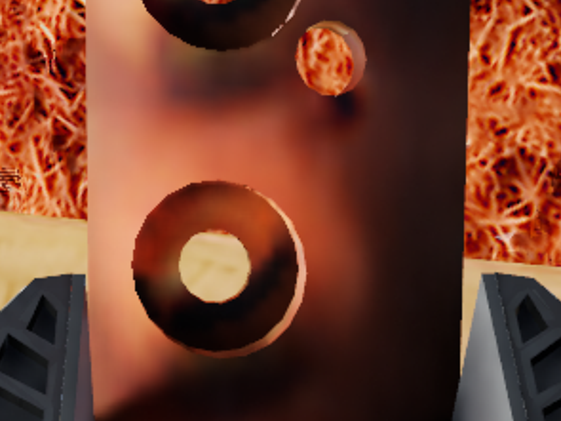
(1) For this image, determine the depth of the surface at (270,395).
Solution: ~5.4 inches
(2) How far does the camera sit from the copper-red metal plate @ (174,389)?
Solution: ~5.4 inches
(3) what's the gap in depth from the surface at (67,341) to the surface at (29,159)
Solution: ~33.4 inches
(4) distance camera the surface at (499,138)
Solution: ~37.1 inches
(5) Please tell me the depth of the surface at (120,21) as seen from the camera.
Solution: ~5.3 inches
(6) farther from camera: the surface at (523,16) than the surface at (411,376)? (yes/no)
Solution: yes
